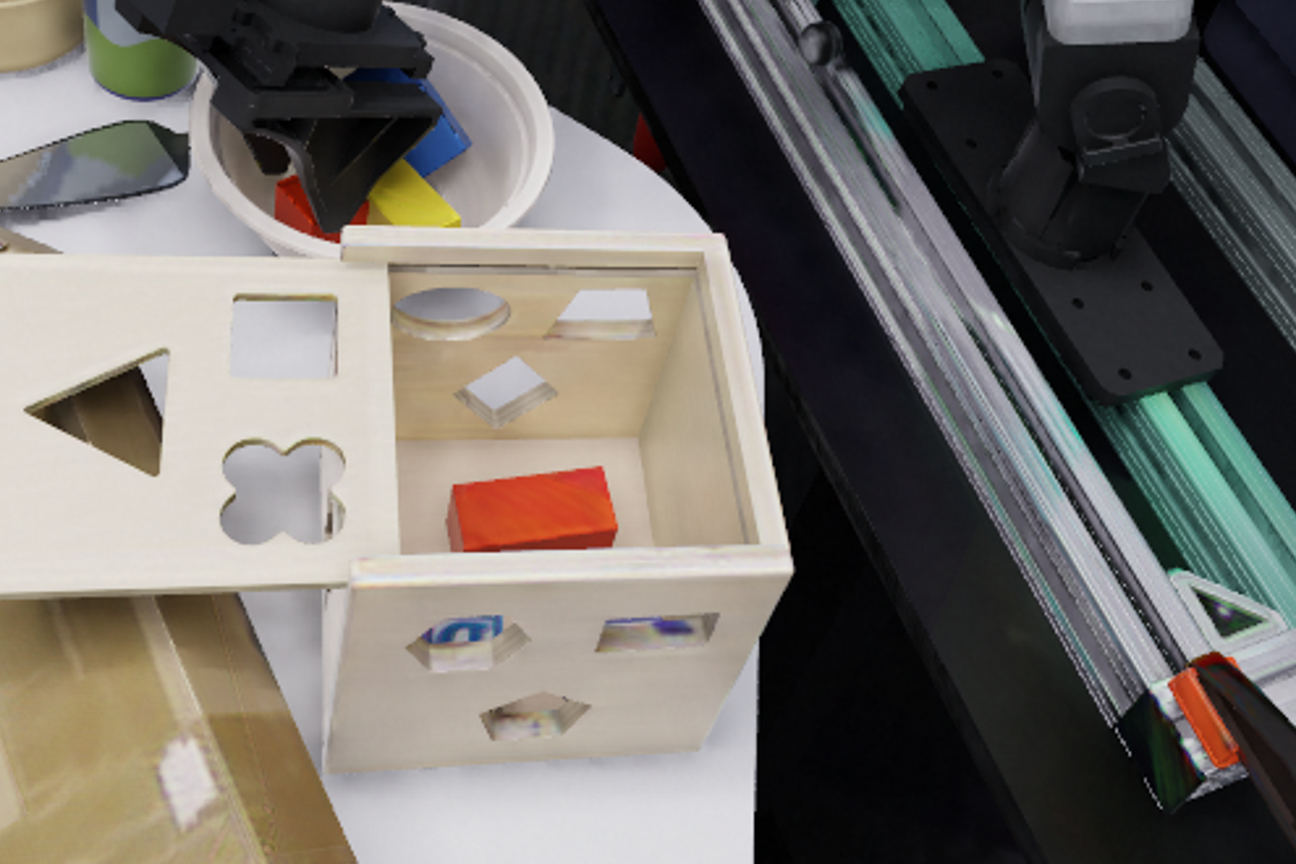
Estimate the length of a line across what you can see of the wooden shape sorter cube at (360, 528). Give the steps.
Actual span: about 19.1 cm
Opposite edges: (342, 233), (375, 772)
Span in the image = sqrt((375 - 342)^2 + (772 - 233)^2) = 540 px
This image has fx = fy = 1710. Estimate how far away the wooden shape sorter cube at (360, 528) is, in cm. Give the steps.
Distance = focal length * actual span / span in the image = 1710 * 19.1 / 540 = 60.5 cm
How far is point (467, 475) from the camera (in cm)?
68.4
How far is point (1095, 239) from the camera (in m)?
0.780
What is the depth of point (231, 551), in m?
0.517
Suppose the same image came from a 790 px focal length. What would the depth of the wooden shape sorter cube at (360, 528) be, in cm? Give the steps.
Distance = focal length * actual span / span in the image = 790 * 19.1 / 540 = 27.9 cm
